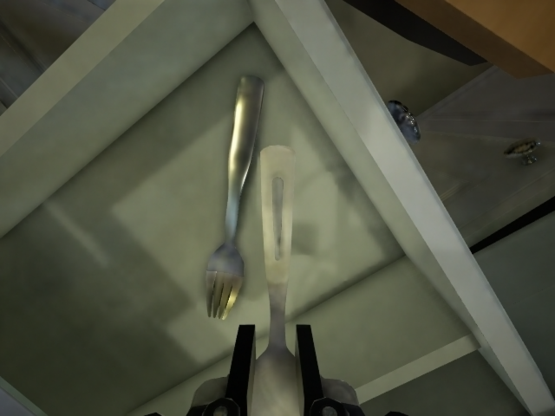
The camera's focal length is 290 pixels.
Question: Fingertips to the metal fork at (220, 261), what's the distance in mm? Digits only.
Answer: 132

